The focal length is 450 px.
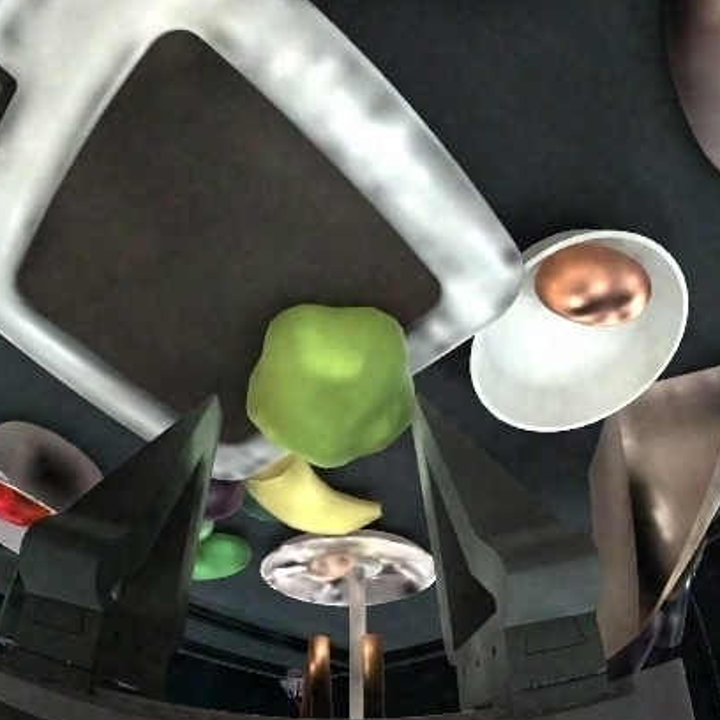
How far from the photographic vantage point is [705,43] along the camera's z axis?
0.288ft

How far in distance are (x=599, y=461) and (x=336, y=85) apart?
0.245 meters

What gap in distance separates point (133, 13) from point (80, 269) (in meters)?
0.080

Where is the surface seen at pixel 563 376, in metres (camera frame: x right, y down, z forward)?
(0.098, 0.008, 0.200)

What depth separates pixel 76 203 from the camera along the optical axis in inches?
4.24

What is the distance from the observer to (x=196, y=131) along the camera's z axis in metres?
0.099

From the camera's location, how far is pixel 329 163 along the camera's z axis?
107 millimetres

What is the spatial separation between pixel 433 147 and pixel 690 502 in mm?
182

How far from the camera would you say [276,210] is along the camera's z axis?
0.114 m

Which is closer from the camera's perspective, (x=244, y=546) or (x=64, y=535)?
(x=64, y=535)

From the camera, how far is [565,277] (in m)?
0.149

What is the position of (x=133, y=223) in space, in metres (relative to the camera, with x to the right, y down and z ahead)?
(-0.065, -0.040, 0.113)

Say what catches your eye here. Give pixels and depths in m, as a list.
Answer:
- brown food (623, 288): 0.148 m
- white star-topped stand (371, 701): 0.221 m

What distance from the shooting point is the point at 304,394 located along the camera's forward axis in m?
0.112

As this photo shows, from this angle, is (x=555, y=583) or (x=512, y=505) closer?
(x=555, y=583)

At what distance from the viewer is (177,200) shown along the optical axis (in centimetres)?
11.0

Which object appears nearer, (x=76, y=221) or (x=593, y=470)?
(x=76, y=221)

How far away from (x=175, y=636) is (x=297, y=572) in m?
0.266
